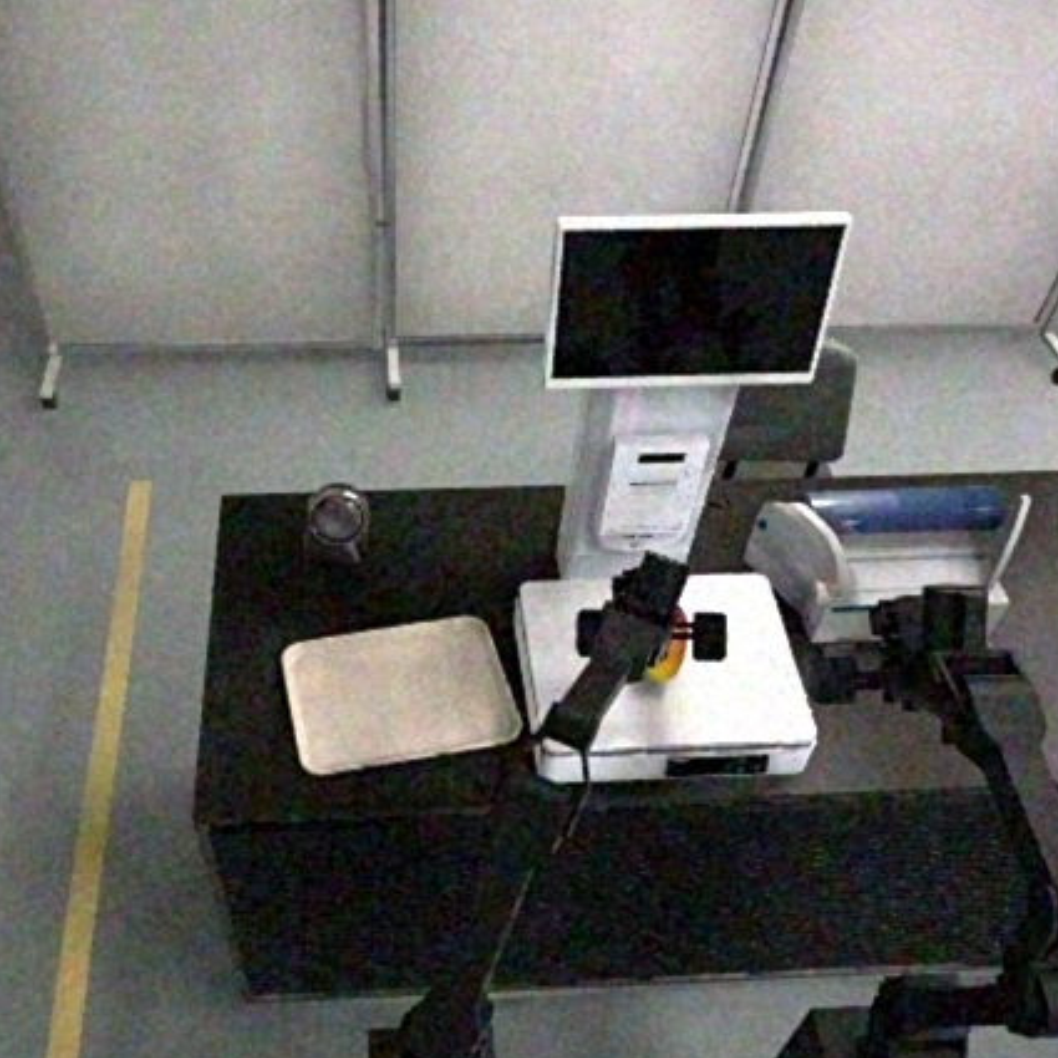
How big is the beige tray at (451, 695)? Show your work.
Physical size ≈ 31.4 cm
Opposite edges: (291, 712), (505, 675)
Size in pixels = √((505 - 291)² + (712 - 675)²) = 217 px
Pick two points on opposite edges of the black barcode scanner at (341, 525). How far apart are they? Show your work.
Physical size ≈ 9.5 cm
Opposite edges: (306, 525), (368, 525)
Size in pixels = 368 - 306 = 62 px
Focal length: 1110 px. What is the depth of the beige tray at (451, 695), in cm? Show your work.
Distance = focal length × physical size / size in pixels = 1110 × 31.4 / 217 = 160.6 cm
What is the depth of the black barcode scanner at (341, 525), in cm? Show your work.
Distance = focal length × physical size / size in pixels = 1110 × 9.5 / 62 = 170.1 cm
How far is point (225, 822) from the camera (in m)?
1.48
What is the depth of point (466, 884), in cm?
165.3
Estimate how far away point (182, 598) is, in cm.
280.8
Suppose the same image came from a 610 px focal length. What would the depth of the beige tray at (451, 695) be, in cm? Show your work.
Distance = focal length × physical size / size in pixels = 610 × 31.4 / 217 = 88.3 cm
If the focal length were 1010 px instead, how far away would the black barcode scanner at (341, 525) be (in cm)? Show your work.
Distance = focal length × physical size / size in pixels = 1010 × 9.5 / 62 = 154.8 cm
